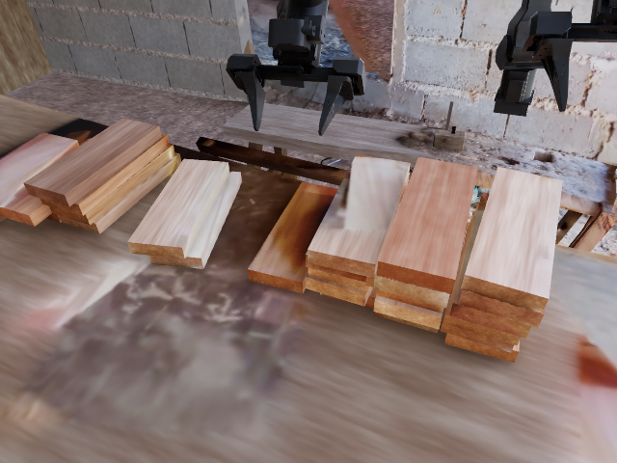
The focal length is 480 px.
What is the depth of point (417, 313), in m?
0.511
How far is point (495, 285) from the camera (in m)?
0.433
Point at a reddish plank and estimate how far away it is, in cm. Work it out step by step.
Pixel: (419, 236)
Opposite edges: (396, 213), (465, 230)
Size in the image = √((465 - 396)² + (230 - 213)²) = 71 px
Actual size ≈ 7.2 cm
Distance from the camera = focal length · actual size / size in the image = 480 · 7.2 / 71 = 48.7 cm
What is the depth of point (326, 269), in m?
0.526
